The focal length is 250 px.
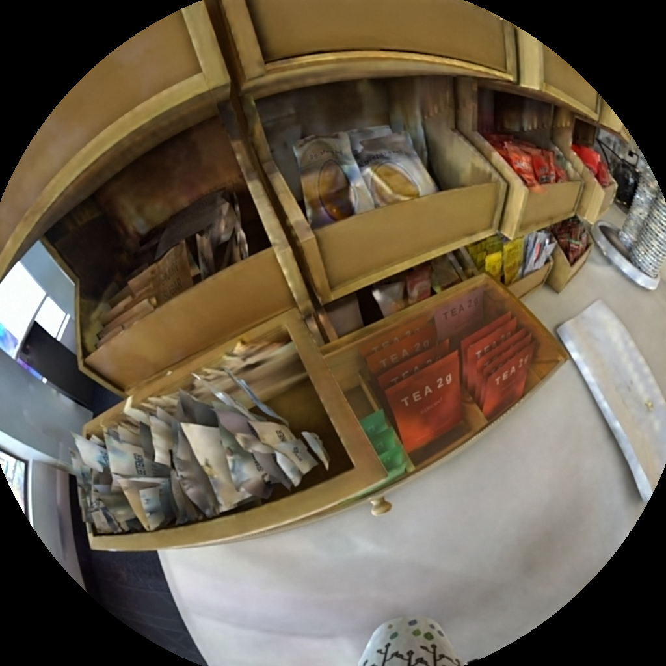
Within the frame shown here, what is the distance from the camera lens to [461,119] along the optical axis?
13.3cm

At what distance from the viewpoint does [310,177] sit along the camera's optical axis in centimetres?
13.2

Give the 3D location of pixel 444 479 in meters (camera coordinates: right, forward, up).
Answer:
(0.102, 0.183, -0.134)

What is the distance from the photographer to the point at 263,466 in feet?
0.242

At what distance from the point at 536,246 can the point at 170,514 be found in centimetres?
40.3

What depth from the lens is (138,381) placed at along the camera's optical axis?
0.138m

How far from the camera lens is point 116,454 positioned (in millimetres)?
70

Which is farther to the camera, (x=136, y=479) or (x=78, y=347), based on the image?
(x=78, y=347)

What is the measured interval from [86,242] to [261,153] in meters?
0.167

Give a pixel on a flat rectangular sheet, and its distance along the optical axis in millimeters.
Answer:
(609, 350), 190 millimeters

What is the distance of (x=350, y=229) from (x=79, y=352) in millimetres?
195

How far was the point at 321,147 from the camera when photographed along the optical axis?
13.4 centimetres

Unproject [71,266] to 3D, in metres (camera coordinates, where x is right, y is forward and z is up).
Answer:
(-0.193, 0.104, 0.049)

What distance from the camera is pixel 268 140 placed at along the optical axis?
0.580 ft

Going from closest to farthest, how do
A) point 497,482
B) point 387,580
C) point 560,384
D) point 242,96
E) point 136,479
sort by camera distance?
1. point 136,479
2. point 242,96
3. point 387,580
4. point 497,482
5. point 560,384

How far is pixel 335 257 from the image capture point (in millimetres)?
136

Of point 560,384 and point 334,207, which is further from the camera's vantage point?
point 560,384

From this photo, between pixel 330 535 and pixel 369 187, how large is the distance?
0.282 m
